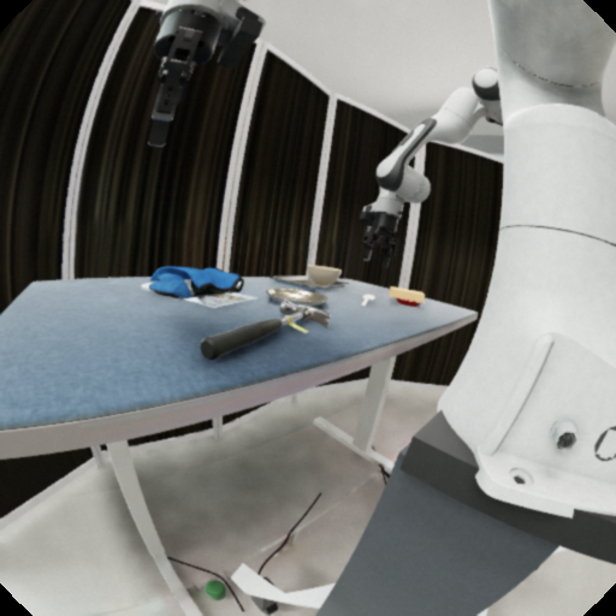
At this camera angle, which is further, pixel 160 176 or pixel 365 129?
pixel 365 129

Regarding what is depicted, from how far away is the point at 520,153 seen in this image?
4.94 inches

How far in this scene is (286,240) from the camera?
1216 millimetres

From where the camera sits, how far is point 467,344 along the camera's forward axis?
5.623ft

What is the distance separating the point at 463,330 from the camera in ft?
5.575

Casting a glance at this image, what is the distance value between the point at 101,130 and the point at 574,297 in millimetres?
1021

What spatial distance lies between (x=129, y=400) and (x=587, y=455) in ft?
1.004

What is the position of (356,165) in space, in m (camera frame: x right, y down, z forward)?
(0.256, -0.748, 1.352)

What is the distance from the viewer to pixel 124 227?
2.339 feet

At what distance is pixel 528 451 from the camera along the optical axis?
0.365 ft

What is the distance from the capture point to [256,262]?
110.5 cm

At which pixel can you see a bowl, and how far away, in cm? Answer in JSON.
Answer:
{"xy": [327, 279], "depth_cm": 93.2}

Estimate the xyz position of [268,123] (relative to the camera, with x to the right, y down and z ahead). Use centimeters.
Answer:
(-15.4, -72.6, 95.0)

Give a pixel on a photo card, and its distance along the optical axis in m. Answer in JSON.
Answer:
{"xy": [206, 298], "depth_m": 0.529}

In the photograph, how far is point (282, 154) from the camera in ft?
3.463

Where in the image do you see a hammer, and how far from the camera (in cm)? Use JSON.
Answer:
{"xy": [219, 347], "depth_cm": 27.3}

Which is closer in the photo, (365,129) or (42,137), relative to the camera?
(42,137)

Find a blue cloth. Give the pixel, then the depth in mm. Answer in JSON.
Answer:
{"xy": [171, 276], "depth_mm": 556}

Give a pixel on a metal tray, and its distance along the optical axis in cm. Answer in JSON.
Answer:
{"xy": [308, 286], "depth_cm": 79.3}

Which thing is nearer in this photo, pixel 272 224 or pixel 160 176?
pixel 160 176

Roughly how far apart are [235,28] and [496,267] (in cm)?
38.8

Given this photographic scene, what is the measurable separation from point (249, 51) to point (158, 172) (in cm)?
61.5
